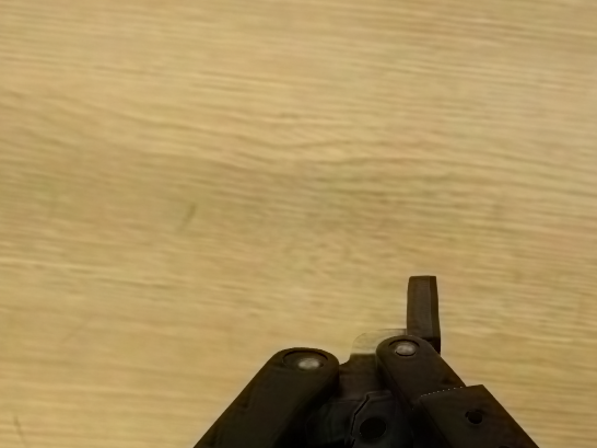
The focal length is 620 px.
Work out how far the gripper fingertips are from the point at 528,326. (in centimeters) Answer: 12.0cm
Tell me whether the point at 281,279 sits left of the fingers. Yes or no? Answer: yes
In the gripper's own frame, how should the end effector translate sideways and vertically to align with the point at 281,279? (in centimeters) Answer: left: 8.8cm and down: 3.6cm
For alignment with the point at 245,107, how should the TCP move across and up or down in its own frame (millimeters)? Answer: left: 100mm and up: 38mm
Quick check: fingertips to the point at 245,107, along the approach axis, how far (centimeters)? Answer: 10.3cm
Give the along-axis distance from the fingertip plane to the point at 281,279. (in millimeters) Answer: 97mm
